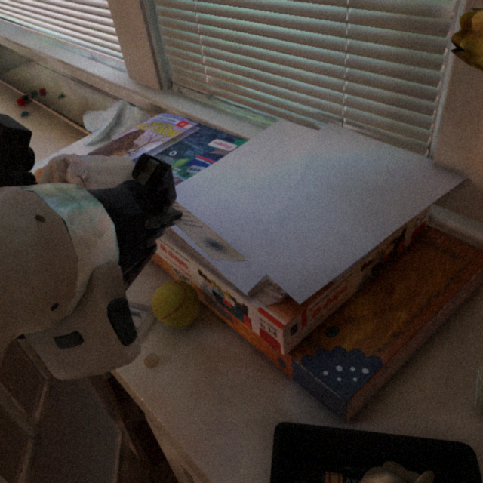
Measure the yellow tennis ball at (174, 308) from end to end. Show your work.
True size ~ 6.1 cm
Opposite edges: (172, 327), (178, 280)
Size in the image = sqrt((178 - 172)**2 + (327 - 280)**2) = 47 px
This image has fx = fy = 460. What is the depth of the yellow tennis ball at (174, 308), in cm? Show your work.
Distance from the camera = focal length * true size / size in the image = 460 * 6.1 / 47 = 59.7 cm
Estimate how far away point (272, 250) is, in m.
0.523
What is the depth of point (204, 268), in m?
0.543
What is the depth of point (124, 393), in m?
1.292
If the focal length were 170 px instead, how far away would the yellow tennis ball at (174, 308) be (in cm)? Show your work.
Distance from the camera = focal length * true size / size in the image = 170 * 6.1 / 47 = 22.1 cm
